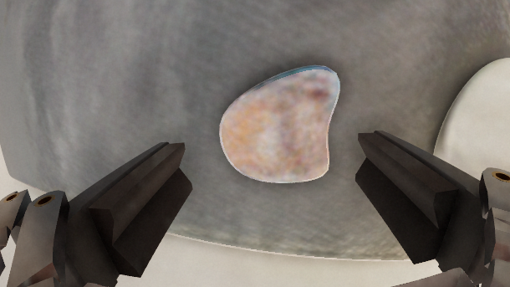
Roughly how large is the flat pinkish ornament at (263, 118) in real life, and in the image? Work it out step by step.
Physical size ≈ 5.0 cm
Endpoints: (224, 113), (328, 128)
Apparent size = sqrt((328 - 224)^2 + (128 - 113)^2) = 105 px
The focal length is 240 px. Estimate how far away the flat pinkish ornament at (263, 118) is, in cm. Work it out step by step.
Depth = focal length * physical size / apparent size = 240 * 5.0 / 105 = 11.4 cm
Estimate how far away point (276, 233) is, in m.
0.147
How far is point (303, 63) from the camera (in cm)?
10.0
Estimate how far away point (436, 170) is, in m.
0.053
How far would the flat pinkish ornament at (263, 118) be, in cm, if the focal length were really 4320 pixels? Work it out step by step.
Depth = focal length * physical size / apparent size = 4320 * 5.0 / 105 = 205.7 cm
